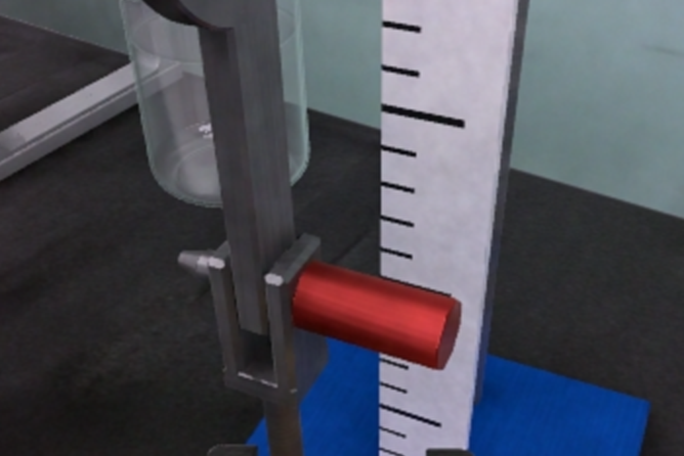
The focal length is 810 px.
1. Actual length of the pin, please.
0.023 m
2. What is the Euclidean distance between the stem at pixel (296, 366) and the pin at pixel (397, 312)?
0.021 m
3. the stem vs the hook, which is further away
the stem
